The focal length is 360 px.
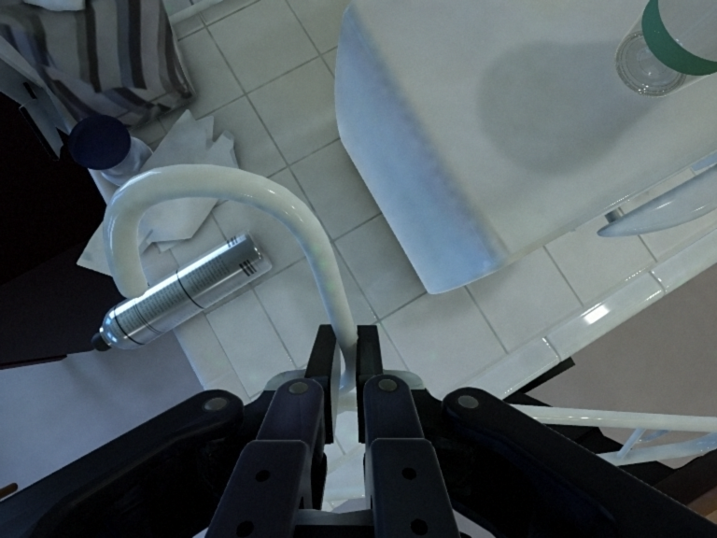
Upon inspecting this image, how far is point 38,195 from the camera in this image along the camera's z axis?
0.672m

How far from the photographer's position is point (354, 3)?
256mm

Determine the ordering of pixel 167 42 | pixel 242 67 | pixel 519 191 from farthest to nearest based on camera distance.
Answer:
1. pixel 242 67
2. pixel 167 42
3. pixel 519 191

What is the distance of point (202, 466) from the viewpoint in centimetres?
8.1

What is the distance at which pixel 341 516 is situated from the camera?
6.1 centimetres

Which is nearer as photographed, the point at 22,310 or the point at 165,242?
the point at 165,242

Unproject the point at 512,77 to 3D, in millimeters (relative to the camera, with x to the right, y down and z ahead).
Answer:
(108, -135, 255)

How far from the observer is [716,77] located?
10.15 inches

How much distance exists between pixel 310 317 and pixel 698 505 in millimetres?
556

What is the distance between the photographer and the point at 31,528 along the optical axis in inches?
2.16

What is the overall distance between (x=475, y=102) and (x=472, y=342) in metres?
0.276

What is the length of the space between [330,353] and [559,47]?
282 mm

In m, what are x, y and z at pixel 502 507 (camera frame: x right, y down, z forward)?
(0.033, 0.055, 0.083)

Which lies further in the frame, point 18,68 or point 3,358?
point 3,358

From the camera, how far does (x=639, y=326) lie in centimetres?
135.6

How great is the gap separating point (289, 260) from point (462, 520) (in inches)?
50.50

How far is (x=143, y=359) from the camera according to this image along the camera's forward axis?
1.298 m
